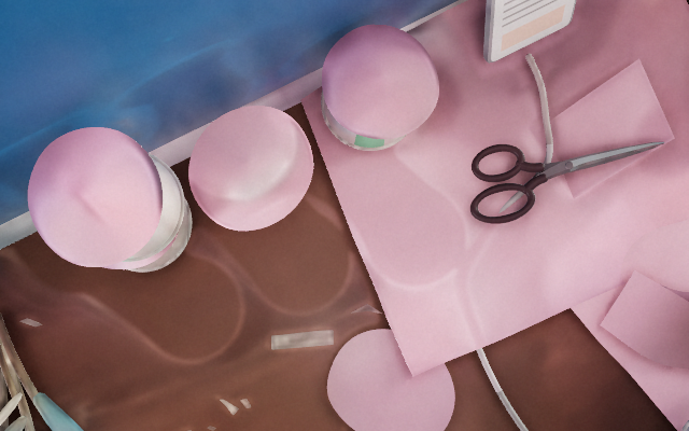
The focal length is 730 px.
Operator: Before the grasp: does the cup house seen at <370, 73> fit within a 1 in grip aperture?
Robot: No
Operator: What is the distance between the camera and the pink scrap seen at <641, 304>?
Robot: 20.6 in
Operator: From where this photo was taken, how far away is the cup house seen at <370, 73>?
Robot: 18.0 in
